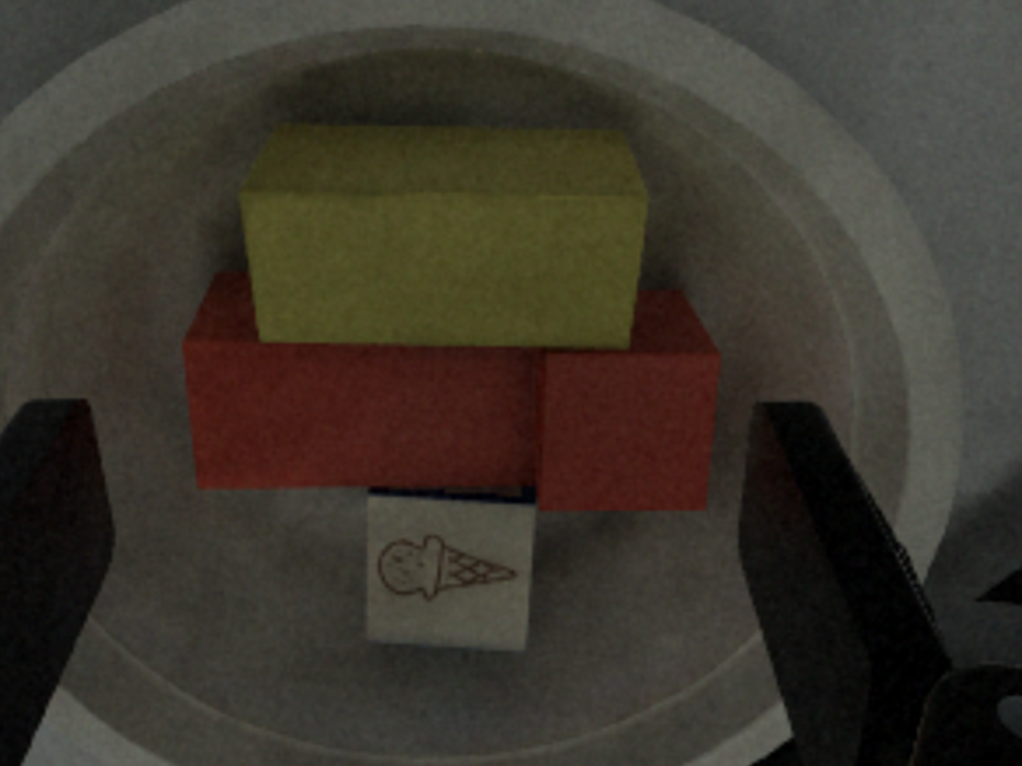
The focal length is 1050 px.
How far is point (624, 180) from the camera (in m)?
0.159
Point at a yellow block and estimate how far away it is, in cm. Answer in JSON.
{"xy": [320, 218], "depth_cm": 15.5}
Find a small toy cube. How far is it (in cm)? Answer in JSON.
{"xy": [481, 564], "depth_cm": 18.5}
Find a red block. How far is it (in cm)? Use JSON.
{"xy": [663, 403], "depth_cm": 17.2}
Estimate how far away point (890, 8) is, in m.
0.185
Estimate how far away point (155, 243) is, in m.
0.188
